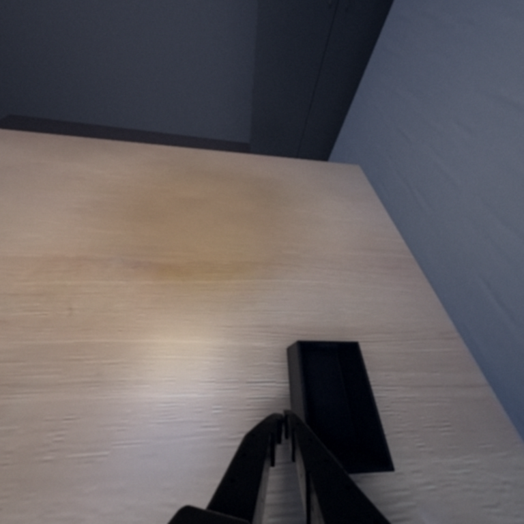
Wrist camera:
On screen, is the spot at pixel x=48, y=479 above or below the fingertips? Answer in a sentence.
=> The spot at pixel x=48, y=479 appears below the fingertips in the picture.
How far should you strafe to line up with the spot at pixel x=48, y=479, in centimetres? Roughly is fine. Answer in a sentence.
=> The left-right offset of the spot at pixel x=48, y=479 with respect to the end effector is 13 cm to the left.
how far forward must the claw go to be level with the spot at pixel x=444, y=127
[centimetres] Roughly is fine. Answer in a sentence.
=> Along where the gripper points, the separation between its tips and the spot at pixel x=444, y=127 is 15 cm.
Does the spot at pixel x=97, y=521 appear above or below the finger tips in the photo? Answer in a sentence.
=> In the photo, the spot at pixel x=97, y=521 is below the finger tips.
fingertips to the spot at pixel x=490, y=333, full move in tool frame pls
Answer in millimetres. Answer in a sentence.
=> In the end effector's own frame, reaching the spot at pixel x=490, y=333 takes a move of 276 mm to the right, 11 mm up and 110 mm forward.
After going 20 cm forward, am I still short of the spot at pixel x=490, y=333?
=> no
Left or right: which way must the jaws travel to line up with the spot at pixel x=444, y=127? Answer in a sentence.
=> The lateral correction needed for the spot at pixel x=444, y=127 is to the right.
